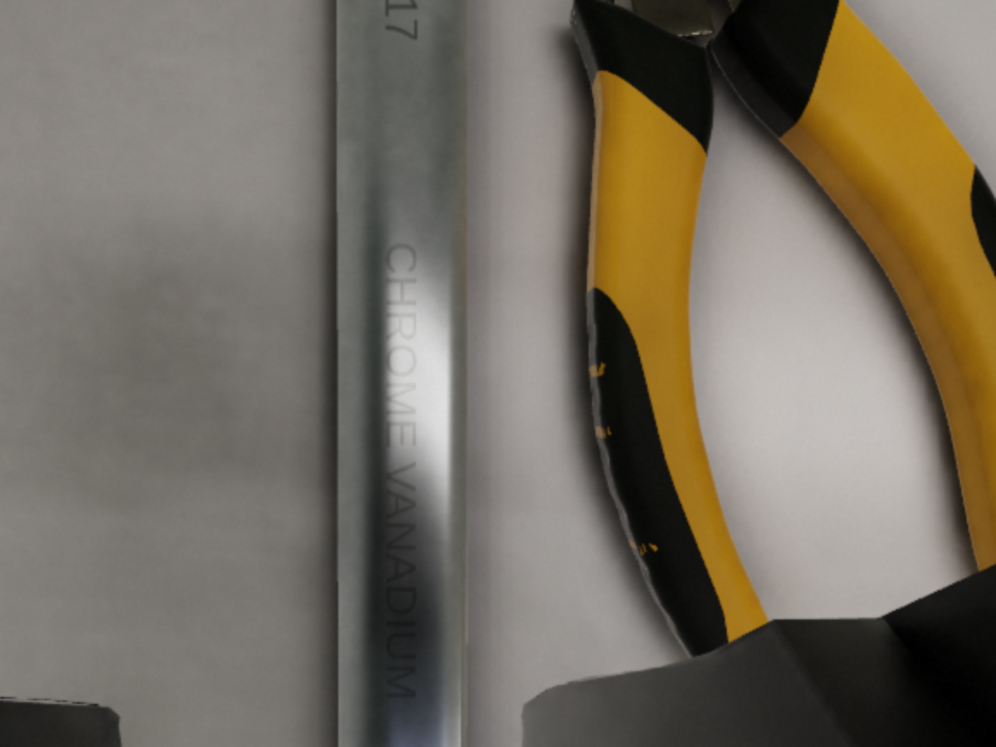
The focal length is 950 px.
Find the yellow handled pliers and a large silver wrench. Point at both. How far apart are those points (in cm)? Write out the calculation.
Yellow handled pliers: at (969, 238), depth ≈ 12.0 cm
Large silver wrench: at (420, 668), depth ≈ 12.6 cm
Difference in the image plane ≈ 8.9 cm
Depth difference = 12.6 - 12.0 = 0.6 cm
Total distance = √(difference in the image plane² + depth difference²) = √(8.9² + 0.6²) = 8.9 cm
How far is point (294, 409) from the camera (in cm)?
13.5
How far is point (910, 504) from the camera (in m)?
0.135
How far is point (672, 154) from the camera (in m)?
0.120
